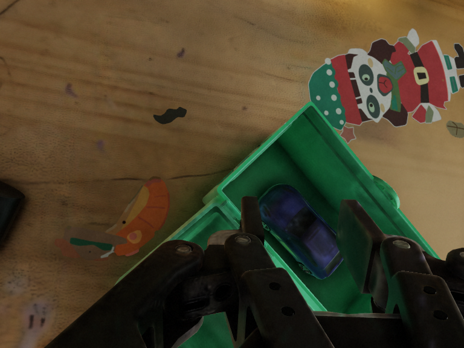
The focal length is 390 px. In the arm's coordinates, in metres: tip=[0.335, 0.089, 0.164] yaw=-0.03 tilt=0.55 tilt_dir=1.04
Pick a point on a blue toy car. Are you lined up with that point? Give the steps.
Blue toy car: pixel (280, 219)
Spot straight below the gripper: (230, 218)
Offset right in the image ≈ 0.028 m
Offset up in the image ≈ 0.000 m
Image right, in the arm's axes = (cos(yaw), sin(yaw)) = (cos(-0.03), sin(-0.03)) = (1.000, -0.030)
Image up, in the arm's axes = (-sin(yaw), cos(yaw)) = (0.030, 1.000)
Move = offset right × image right + offset up × image up = 0.028 × (1.000, -0.030) + 0.000 × (0.030, 1.000) = (0.028, -0.001) m
New position = tip + move = (0.335, 0.089) + (0.028, -0.001) = (0.363, 0.088) m
Length of the move = √(0.028² + (-0.001)²) = 0.028 m
Lined up (within 0.02 m)? 0.028 ≥ 0.02, so no
